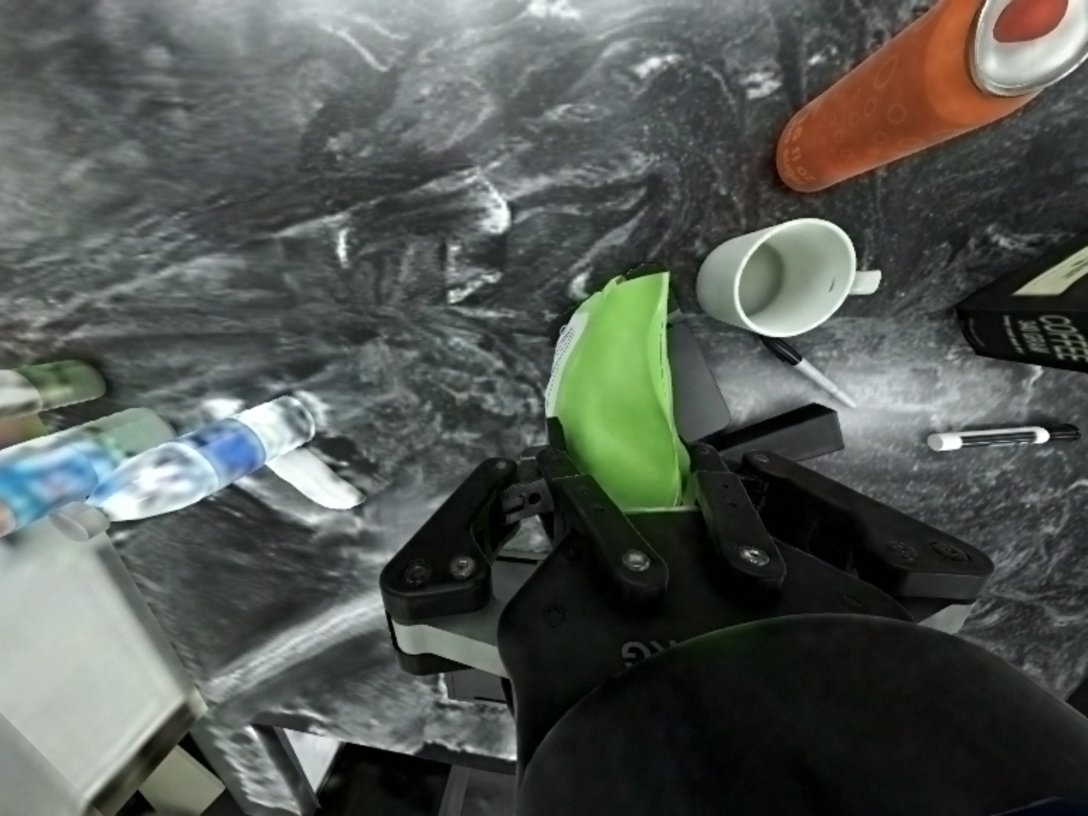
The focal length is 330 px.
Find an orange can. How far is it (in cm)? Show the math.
Location: (884, 95)
Edge pixels: (908, 25), (953, 137)
Size in the image = sqrt((953 - 908)^2 + (137 - 25)^2) = 121 px
Actual size ≈ 6.3 cm
Depth = focal length * actual size / size in the image = 330 * 6.3 / 121 = 17.2 cm
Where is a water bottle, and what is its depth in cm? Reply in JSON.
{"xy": [157, 468], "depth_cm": 30.4}
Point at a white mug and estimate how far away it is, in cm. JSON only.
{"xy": [765, 299], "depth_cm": 32.7}
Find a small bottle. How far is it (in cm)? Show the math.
Location: (72, 388)
Edge pixels: (43, 364), (54, 407)
Size in the image = sqrt((54 - 43)^2 + (407 - 364)^2) = 44 px
Actual size ≈ 5.7 cm
Depth = focal length * actual size / size in the image = 330 * 5.7 / 44 = 42.8 cm
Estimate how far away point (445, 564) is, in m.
0.07
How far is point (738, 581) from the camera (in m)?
0.07
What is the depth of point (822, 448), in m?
0.35
